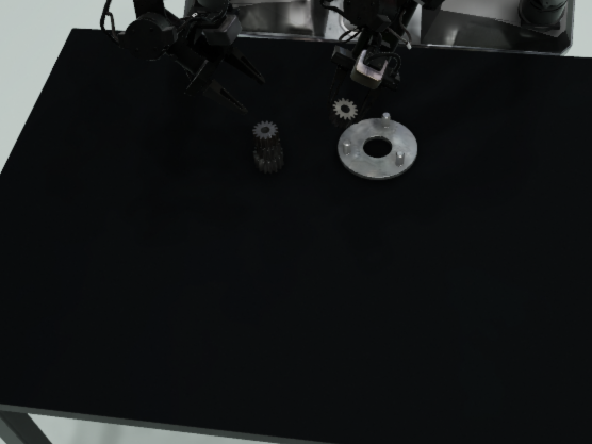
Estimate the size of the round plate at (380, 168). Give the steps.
Physical size ≈ 13.7 cm
Edge pixels: (340, 161), (414, 136)
Apparent size = √((414 - 340)² + (161 - 136)²) = 78 px
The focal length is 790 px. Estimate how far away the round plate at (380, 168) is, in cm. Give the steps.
Depth = focal length · physical size / apparent size = 790 · 13.7 / 78 = 138.8 cm
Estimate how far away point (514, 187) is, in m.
1.292
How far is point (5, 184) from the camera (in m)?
1.353
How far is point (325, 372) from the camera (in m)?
1.111
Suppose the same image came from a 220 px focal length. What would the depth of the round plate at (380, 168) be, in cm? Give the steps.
Depth = focal length · physical size / apparent size = 220 · 13.7 / 78 = 38.6 cm
